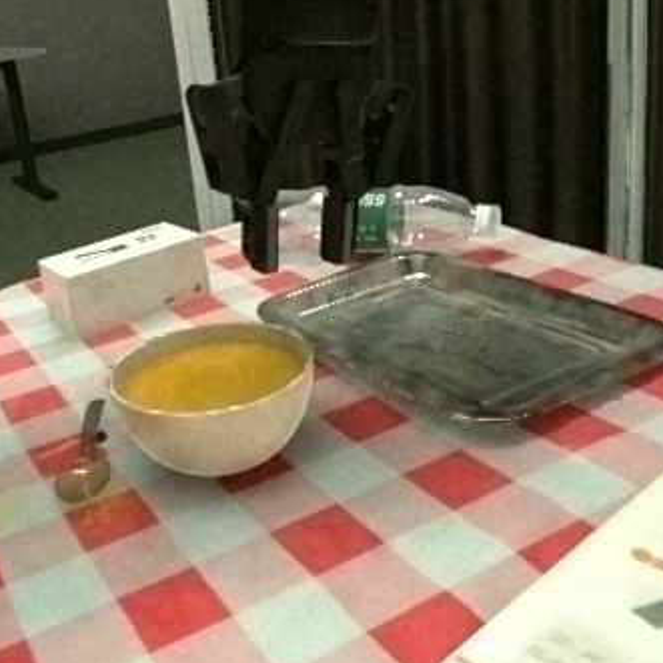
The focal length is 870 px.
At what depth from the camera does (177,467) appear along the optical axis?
0.461 m

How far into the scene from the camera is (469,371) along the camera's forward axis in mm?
562

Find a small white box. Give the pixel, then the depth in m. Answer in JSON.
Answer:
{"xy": [115, 297], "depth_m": 0.674}

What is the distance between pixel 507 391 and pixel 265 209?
18.5 centimetres

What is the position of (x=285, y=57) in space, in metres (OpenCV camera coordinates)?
(-0.024, -0.142, 0.438)

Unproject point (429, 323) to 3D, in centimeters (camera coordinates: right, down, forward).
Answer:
(6.9, -0.7, 63.5)

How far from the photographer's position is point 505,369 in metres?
0.561

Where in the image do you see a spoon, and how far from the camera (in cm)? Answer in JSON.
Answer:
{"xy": [95, 467], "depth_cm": 48.6}

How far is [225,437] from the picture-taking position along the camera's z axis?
438mm

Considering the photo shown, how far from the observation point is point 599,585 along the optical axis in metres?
0.324

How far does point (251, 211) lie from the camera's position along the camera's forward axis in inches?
18.14

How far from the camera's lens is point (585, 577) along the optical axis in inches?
12.91

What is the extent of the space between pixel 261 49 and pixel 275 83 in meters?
0.019

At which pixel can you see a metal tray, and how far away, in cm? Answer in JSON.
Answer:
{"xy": [559, 351], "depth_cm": 57.8}

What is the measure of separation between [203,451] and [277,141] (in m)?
0.164

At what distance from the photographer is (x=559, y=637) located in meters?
0.302

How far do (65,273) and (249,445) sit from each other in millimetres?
281

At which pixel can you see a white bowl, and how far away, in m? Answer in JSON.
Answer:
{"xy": [233, 445], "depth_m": 0.443}

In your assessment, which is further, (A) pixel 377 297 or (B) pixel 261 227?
(A) pixel 377 297
